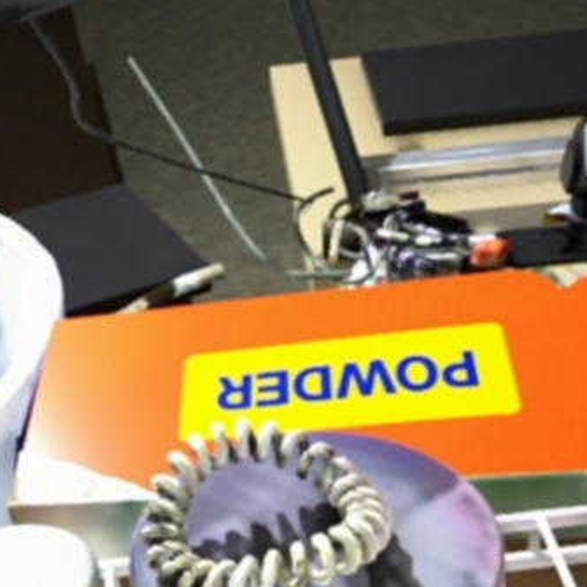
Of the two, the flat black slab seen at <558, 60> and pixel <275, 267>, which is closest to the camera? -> pixel <275, 267>
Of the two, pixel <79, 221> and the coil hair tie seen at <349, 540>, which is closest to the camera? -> coil hair tie seen at <349, 540>
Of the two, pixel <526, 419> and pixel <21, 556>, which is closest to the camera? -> pixel <21, 556>
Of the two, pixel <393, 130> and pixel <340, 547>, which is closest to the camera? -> pixel <340, 547>
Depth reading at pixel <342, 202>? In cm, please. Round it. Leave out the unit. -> 151
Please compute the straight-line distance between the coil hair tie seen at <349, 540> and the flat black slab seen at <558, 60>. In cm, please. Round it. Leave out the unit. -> 163
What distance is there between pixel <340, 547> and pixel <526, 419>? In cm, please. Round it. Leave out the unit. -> 26
